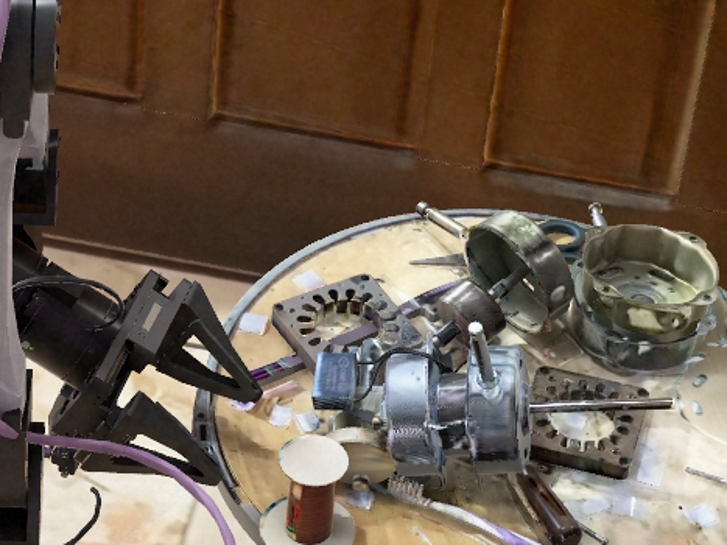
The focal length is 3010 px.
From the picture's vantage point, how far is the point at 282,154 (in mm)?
2598

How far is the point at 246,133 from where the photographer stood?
101.93 inches

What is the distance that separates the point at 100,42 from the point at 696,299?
0.793 metres

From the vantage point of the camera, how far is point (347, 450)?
6.022 feet

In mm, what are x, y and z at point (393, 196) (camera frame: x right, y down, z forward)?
(26, -65, 2606)

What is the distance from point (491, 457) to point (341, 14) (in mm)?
750

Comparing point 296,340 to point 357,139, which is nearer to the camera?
point 296,340

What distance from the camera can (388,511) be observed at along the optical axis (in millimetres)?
1853

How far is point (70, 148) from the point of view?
2.638m

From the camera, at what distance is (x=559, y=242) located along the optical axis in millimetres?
2053

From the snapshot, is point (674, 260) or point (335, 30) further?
point (335, 30)

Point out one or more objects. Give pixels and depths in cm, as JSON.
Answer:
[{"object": "grey motor", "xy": [397, 418], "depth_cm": 182.5}, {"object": "copper wire spool", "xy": [326, 536], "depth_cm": 182.6}, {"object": "square stator plate", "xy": [299, 326], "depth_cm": 194.3}, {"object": "olive metal housing", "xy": [639, 257], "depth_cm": 200.7}]

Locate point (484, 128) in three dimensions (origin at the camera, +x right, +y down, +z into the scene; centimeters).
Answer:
(10.2, -12.1, 253.8)

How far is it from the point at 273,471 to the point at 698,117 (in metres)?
0.746

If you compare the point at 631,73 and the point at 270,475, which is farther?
the point at 631,73

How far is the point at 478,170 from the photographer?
8.429ft

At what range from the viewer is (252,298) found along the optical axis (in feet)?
6.518

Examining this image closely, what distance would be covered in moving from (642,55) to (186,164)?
0.424 m
